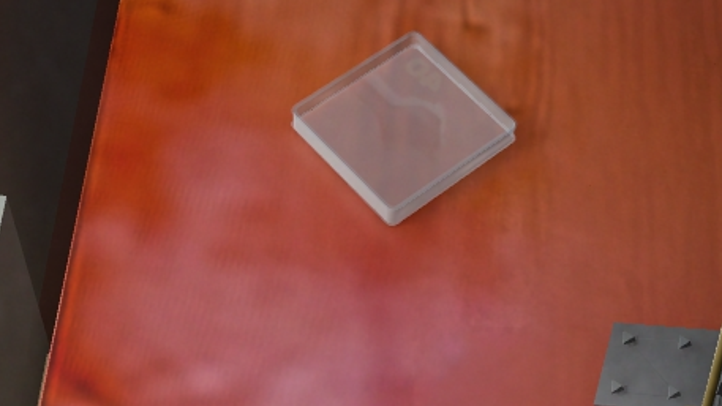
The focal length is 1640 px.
Measured in 3D, the distance from the clear plastic lid at (375, 120) to point (300, 24) is 62 mm.
As the crow flies, point (665, 177) to point (607, 133) is 31 mm.
Measured from the camera, point (665, 177) is 670 mm away.
Point (507, 256) and point (190, 307) are 126 mm apart.
From the viewpoint of this photo, the clear plastic lid at (375, 120) is 682 mm away.
The estimated distance from point (403, 223) to point (293, 289) is 53 mm.
